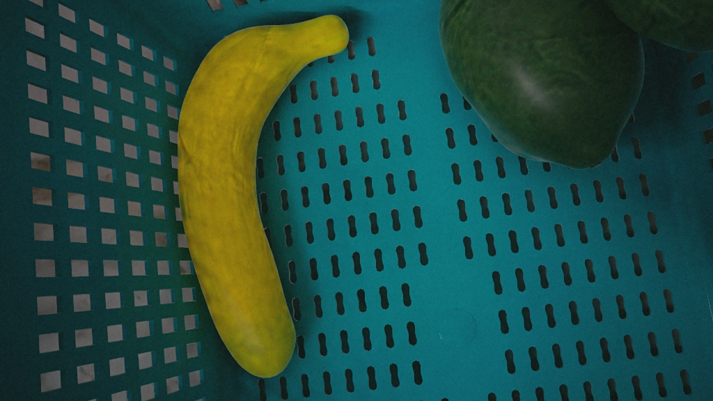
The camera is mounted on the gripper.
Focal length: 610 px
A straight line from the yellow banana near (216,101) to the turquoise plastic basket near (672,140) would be 18 cm long.
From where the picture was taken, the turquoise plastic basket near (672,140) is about 24 cm away.
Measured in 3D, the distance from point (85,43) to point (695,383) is 25 cm.
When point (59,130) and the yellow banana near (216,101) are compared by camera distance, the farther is the yellow banana near (216,101).
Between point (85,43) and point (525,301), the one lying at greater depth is point (525,301).
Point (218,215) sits 23 cm from the camera.
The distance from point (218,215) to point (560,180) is 13 cm.
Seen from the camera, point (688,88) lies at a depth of 23 cm.
